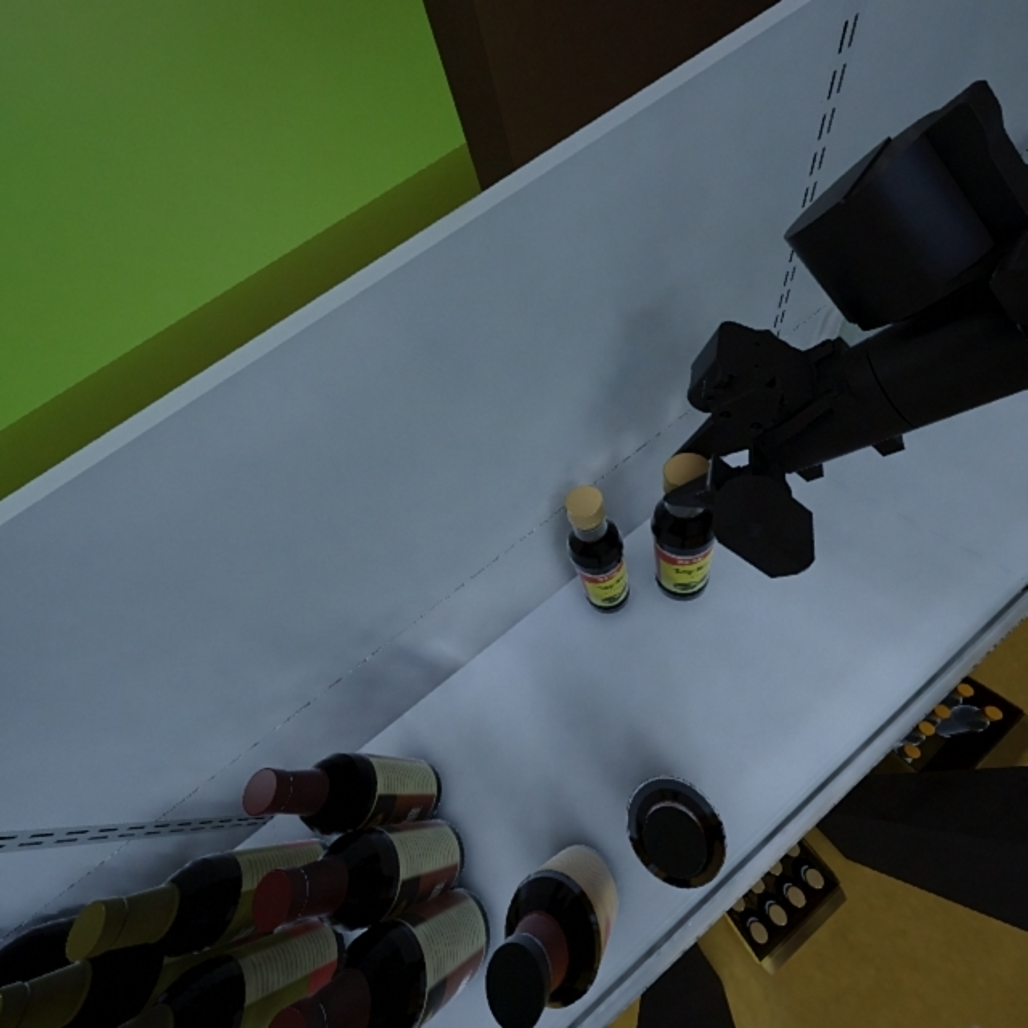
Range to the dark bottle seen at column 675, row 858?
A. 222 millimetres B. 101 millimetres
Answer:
A
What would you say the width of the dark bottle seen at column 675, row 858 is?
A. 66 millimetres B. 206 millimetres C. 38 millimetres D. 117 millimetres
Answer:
A
